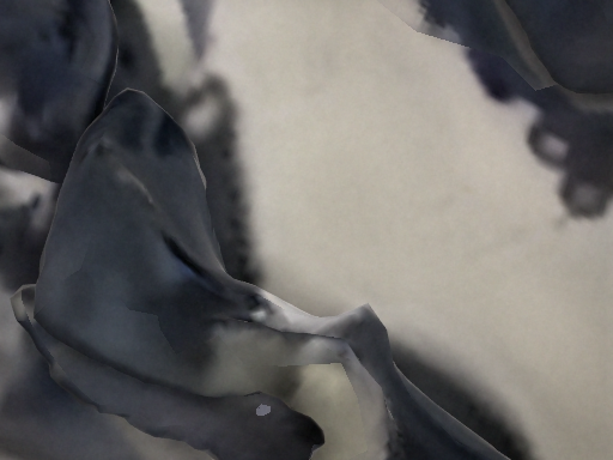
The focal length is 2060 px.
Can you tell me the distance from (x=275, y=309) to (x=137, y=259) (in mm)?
44

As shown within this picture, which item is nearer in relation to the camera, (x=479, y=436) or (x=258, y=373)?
(x=258, y=373)

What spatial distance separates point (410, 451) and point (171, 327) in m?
0.078

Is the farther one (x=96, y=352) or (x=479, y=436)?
(x=479, y=436)

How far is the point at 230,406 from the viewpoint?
589 mm

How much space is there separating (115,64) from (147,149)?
0.041 m

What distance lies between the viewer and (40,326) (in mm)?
605

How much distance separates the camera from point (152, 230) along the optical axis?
1.943 ft

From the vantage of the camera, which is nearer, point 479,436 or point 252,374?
point 252,374

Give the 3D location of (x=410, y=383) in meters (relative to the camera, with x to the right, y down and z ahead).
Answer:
(0.031, 0.047, 0.625)

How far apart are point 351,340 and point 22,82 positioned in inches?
4.95

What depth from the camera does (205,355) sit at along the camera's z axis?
58.9 cm

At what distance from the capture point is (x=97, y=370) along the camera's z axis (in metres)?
0.603

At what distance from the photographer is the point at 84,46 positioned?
624mm

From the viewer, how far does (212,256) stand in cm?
61.6

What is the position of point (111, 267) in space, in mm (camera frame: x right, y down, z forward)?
(-56, 11, 593)

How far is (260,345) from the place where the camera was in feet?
1.922

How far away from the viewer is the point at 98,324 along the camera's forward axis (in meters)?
0.597

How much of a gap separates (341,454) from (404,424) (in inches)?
0.94

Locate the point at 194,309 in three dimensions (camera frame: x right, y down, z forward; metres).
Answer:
(-0.032, 0.023, 0.594)

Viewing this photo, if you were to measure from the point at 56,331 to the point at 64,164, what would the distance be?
5.5 centimetres
